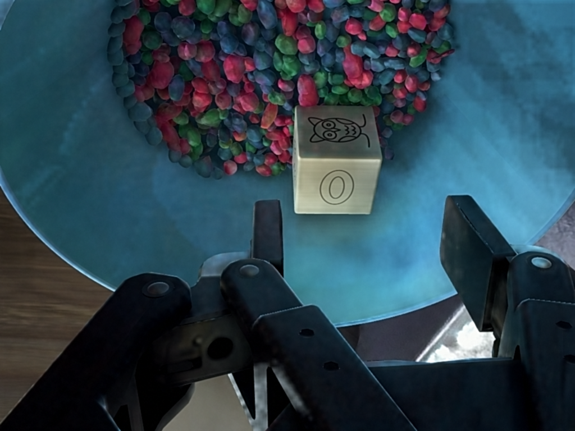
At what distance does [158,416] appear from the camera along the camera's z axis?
0.383 ft

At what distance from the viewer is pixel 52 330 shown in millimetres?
361

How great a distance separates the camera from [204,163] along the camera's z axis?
24.3cm

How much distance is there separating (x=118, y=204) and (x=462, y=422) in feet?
0.528

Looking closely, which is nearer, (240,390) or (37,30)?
(240,390)

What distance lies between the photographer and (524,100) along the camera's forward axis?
18.9 cm

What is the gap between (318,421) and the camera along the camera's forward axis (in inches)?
3.16

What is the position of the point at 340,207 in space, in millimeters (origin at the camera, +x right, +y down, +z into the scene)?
(20, -3, 227)

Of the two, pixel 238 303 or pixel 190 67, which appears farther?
pixel 190 67

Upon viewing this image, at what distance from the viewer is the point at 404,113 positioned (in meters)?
0.238

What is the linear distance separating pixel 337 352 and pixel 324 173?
12.7cm

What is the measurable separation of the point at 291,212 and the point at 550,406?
177 millimetres

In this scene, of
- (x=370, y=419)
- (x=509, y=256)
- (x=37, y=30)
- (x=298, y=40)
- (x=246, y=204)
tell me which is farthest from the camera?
(x=246, y=204)

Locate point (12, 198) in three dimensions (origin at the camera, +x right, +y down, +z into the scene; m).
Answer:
(-0.082, -0.005, 0.179)

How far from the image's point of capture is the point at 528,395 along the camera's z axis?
8.9cm

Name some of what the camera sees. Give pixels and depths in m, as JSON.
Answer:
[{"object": "small block", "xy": [347, 156], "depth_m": 0.209}]

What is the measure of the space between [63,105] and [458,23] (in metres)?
0.133

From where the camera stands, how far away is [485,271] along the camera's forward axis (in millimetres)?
138
